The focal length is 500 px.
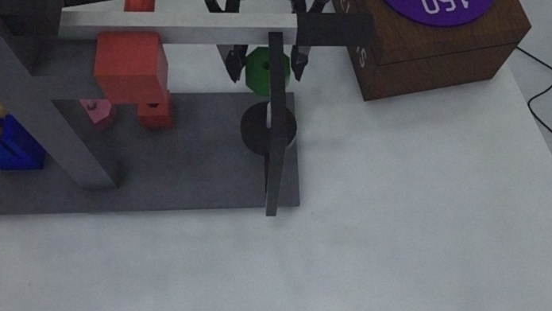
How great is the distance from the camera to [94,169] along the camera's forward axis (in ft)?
1.614

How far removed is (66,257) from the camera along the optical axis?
521 mm

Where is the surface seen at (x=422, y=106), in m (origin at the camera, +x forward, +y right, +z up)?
(0.604, 0.179, 0.059)

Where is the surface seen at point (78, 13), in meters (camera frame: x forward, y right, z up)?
(0.349, -0.133, 0.096)

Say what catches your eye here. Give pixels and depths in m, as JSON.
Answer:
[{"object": "disc", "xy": [440, 1], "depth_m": 0.531}, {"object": "rig", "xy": [207, 134], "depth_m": 0.570}, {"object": "case", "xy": [483, 50], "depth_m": 0.550}]

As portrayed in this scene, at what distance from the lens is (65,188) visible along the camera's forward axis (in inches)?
21.28

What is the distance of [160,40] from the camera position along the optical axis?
14.11 inches

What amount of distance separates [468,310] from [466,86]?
0.275 m

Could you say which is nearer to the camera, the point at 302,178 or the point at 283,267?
the point at 283,267

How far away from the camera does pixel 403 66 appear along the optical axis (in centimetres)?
54.4

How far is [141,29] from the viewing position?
0.350 m

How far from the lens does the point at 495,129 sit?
0.594m

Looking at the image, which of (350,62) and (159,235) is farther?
(350,62)

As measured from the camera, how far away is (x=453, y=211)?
1.806 ft

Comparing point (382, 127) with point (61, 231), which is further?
point (382, 127)

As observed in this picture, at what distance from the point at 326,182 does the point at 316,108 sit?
9.5 centimetres

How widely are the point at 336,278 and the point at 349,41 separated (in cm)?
26.0

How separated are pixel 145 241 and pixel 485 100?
1.424ft
